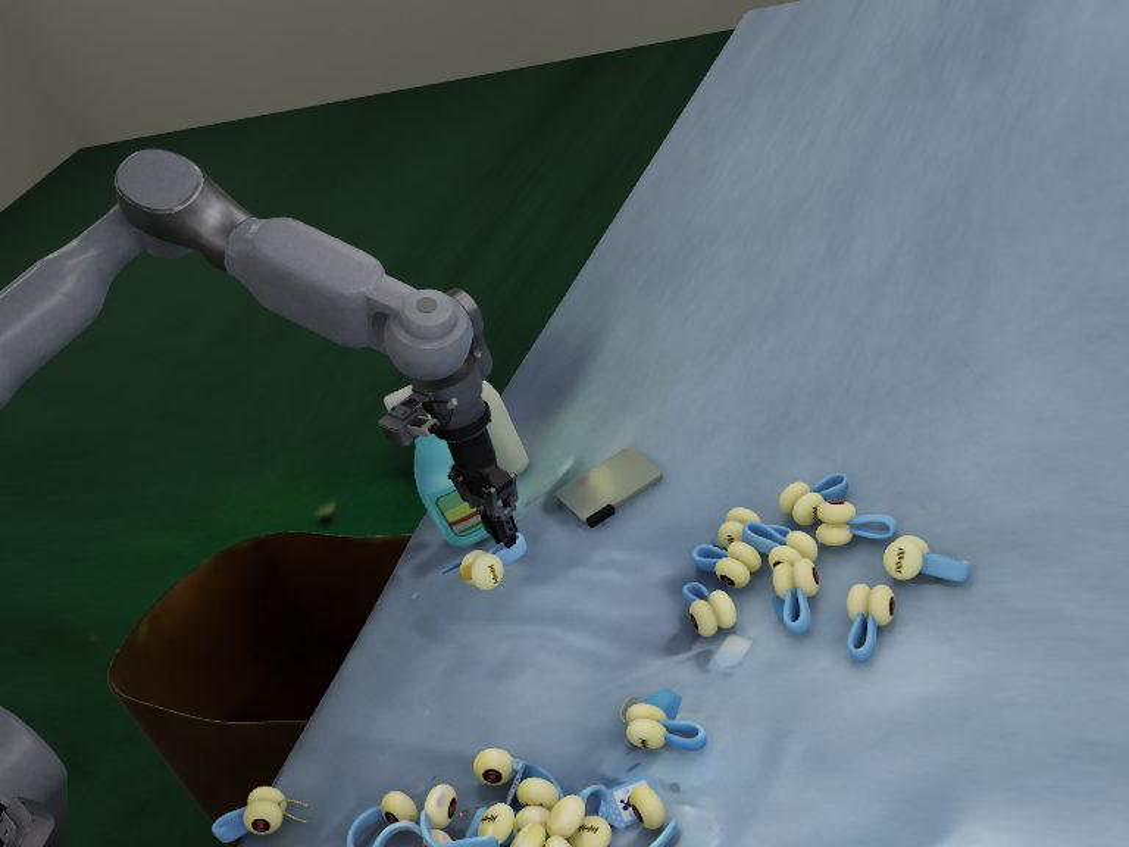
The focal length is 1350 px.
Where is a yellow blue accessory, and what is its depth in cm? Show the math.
Pixel: (484, 577)
Edges: (465, 582), (524, 539)
Apparent size = √((524 - 465)² + (582 - 539)²) = 73 px
Actual size ≈ 8.9 cm
Depth = focal length · actual size / apparent size = 1350 · 8.9 / 73 = 164.6 cm
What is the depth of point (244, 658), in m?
2.384
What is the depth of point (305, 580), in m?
2.334
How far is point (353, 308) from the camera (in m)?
1.458
